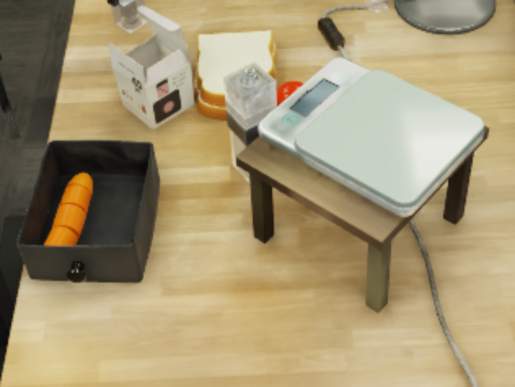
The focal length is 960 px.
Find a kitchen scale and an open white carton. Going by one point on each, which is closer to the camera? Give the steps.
Kitchen scale: at (354, 111), depth ≈ 104.4 cm
Open white carton: at (167, 67), depth ≈ 124.2 cm
Depths: 104.4 < 124.2
Answer: kitchen scale
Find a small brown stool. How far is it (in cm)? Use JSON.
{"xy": [339, 198], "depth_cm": 99.3}
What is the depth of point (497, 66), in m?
1.34
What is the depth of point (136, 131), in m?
1.29
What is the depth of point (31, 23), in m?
2.65
